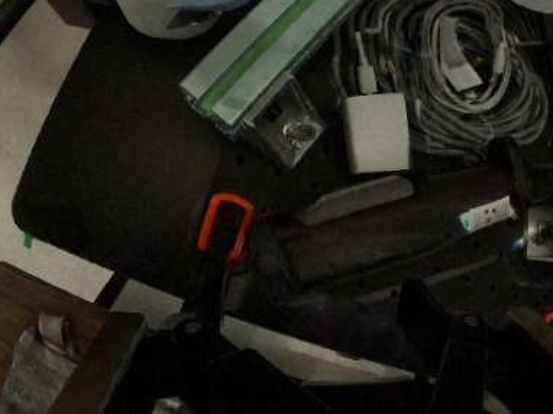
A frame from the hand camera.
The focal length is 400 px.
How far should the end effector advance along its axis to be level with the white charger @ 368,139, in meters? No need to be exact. about 0.08 m
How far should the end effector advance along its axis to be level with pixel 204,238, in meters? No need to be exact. about 0.08 m
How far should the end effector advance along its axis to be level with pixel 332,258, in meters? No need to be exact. about 0.04 m
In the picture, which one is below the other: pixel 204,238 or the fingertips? the fingertips
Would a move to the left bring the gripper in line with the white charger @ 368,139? nope
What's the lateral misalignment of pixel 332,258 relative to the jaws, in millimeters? 18 mm to the right
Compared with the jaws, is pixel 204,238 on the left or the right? left
